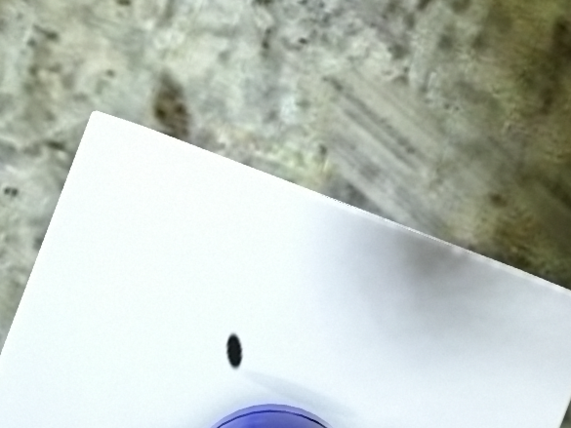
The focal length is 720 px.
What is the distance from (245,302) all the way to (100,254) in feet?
0.091

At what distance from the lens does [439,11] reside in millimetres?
174

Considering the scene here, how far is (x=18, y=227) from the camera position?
176 mm

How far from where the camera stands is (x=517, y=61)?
175mm

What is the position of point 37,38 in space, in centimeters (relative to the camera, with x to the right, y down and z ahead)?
(-6.1, -4.3, 17.3)

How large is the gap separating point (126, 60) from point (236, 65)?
0.089 ft

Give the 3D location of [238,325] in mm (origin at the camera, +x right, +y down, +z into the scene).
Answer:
(-9, 20, 131)

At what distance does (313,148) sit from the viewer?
6.92 inches

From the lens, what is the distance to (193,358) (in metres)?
0.131

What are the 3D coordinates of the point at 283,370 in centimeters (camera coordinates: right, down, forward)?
(0.0, 2.8, 13.2)

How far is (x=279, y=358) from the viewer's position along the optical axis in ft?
0.431

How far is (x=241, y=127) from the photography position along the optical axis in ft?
0.575

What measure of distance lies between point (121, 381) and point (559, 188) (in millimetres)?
113

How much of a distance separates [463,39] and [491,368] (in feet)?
0.270

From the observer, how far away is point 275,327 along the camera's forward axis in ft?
0.430

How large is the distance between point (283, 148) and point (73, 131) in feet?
0.170

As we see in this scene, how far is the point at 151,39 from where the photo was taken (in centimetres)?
17.3
